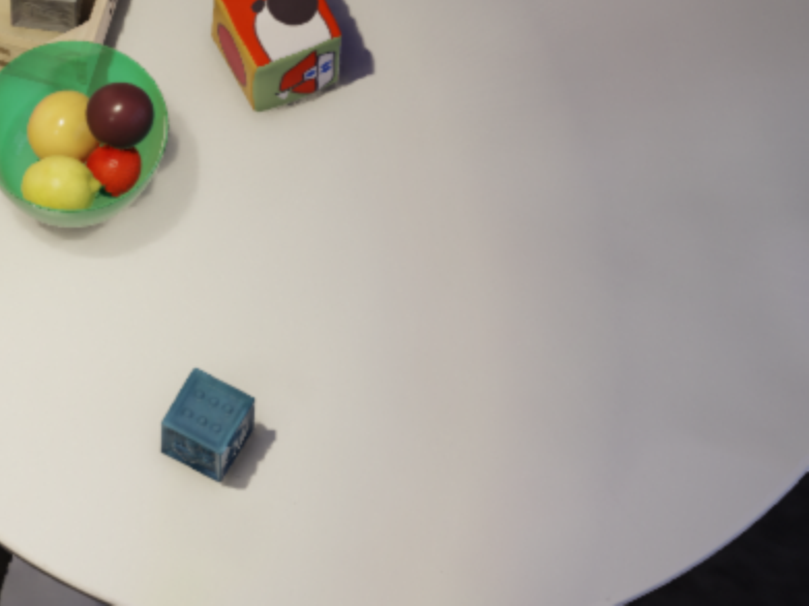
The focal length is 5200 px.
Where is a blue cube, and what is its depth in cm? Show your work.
Position in the image: (207, 433)
Endpoints: (186, 465), (229, 384)
Size in the image = √((229 - 186)² + (465 - 384)²) = 92 px
Actual size ≈ 7.4 cm
Depth = focal length · actual size / size in the image = 5200 · 7.4 / 92 = 418.3 cm
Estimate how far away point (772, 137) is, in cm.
413.7
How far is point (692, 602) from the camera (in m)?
5.110
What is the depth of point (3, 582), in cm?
511.2
